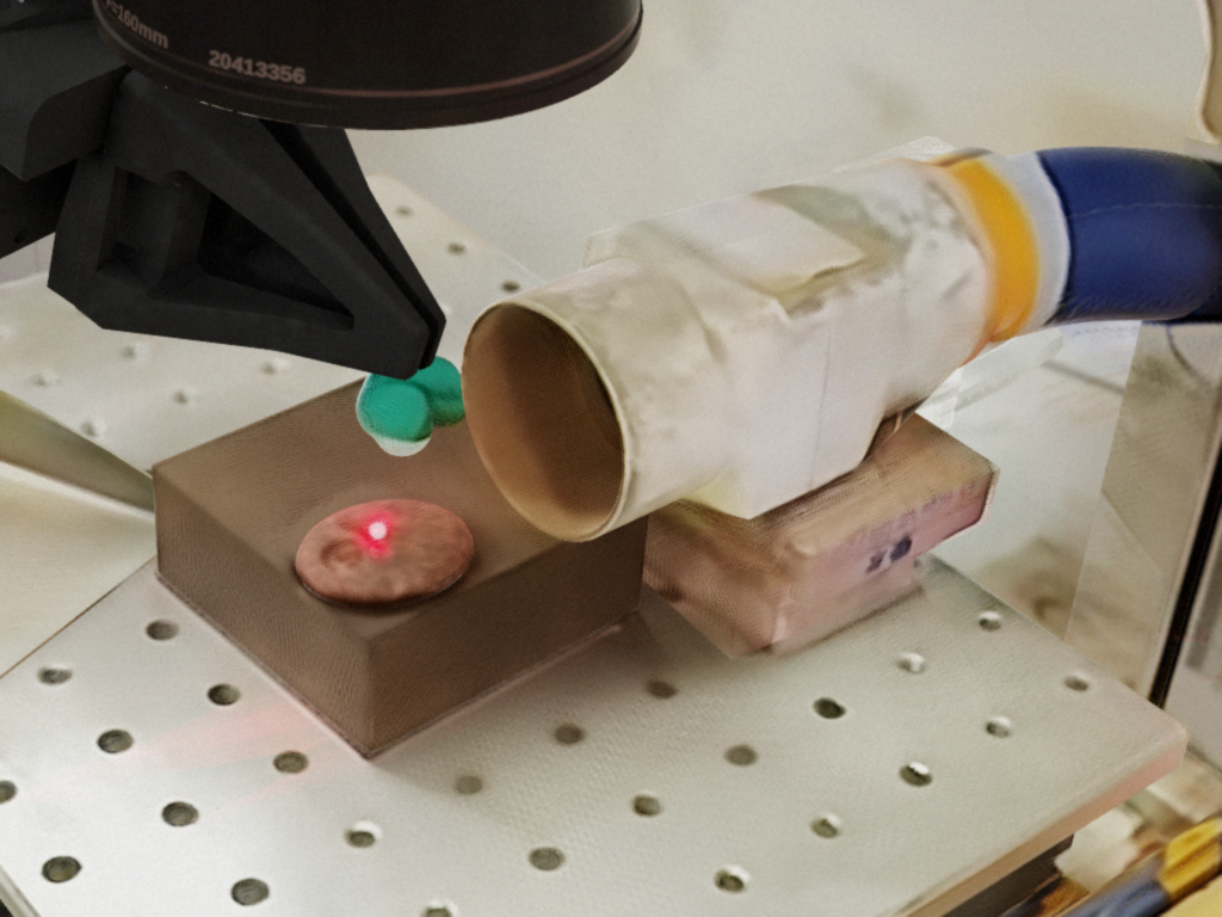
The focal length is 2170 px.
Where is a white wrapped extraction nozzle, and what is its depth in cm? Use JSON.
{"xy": [785, 306], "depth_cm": 42.9}
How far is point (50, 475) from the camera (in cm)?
49.6
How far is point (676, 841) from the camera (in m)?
0.419
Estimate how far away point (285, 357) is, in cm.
55.1
